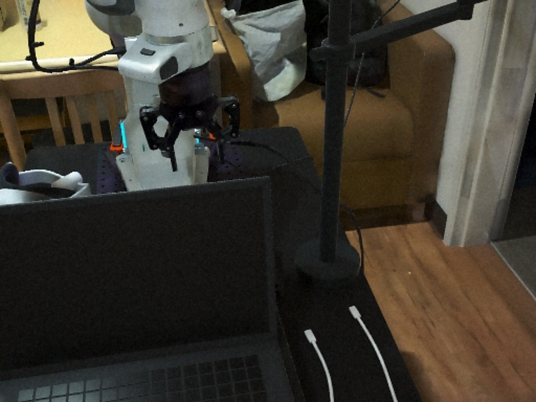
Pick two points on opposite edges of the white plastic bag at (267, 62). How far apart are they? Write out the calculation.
Physical size ~ 30.4 cm
Edge pixels: (262, 10), (271, 100)
Size in pixels = sqrt((271 - 262)**2 + (100 - 10)**2) = 90 px
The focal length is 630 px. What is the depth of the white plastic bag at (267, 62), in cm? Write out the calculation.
Depth = focal length * physical size / size in pixels = 630 * 30.4 / 90 = 212.8 cm
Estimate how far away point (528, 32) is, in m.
1.833
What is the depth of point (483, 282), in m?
2.112
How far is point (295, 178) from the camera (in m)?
1.303
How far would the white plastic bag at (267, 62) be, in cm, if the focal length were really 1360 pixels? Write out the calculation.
Depth = focal length * physical size / size in pixels = 1360 * 30.4 / 90 = 459.4 cm
